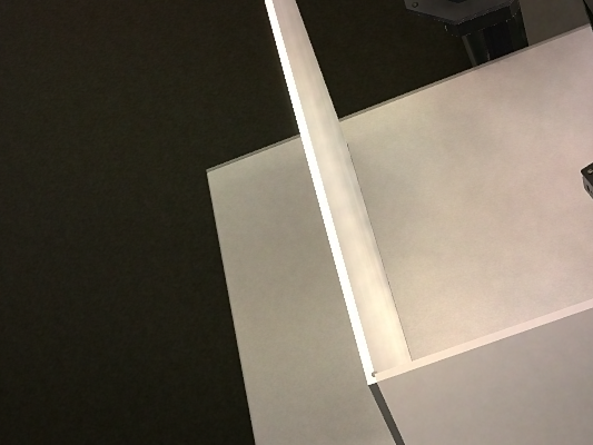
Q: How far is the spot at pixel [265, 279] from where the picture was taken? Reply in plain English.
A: Around 1.42 m.
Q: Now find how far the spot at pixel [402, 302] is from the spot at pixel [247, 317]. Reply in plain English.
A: Roughly 0.19 m in a straight line.
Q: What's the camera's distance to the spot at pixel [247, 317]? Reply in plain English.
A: The camera is 1.40 m from the spot at pixel [247, 317].
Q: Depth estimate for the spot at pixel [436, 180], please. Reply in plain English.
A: 1.42 m or so.
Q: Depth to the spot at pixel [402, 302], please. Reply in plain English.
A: It's roughly 1.35 m from the lens.
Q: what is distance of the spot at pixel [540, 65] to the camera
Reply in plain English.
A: Somewhere near 1.47 m.
